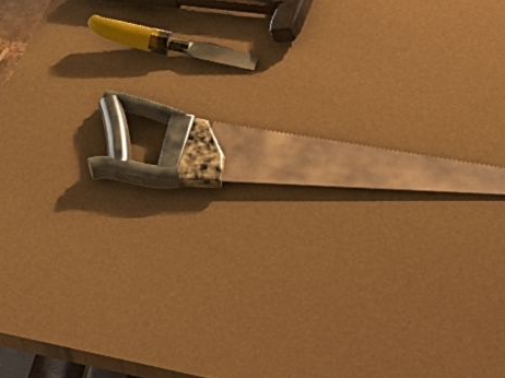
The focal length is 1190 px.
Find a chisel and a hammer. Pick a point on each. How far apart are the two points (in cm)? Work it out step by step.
Chisel: pixel (127, 38), depth ≈ 145.7 cm
Hammer: pixel (291, 0), depth ≈ 146.6 cm
Gap in the image plane ≈ 20.8 cm
Depth gap = 146.6 - 145.7 = 0.9 cm
Distance = sqrt(gap in the image plane^2 + depth gap^2) = sqrt(20.8^2 + 0.9^2) = 20.8 cm
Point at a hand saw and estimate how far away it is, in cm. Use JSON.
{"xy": [297, 156], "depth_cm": 133.6}
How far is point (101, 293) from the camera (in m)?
1.255
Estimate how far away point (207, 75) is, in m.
1.441
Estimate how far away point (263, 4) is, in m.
1.474
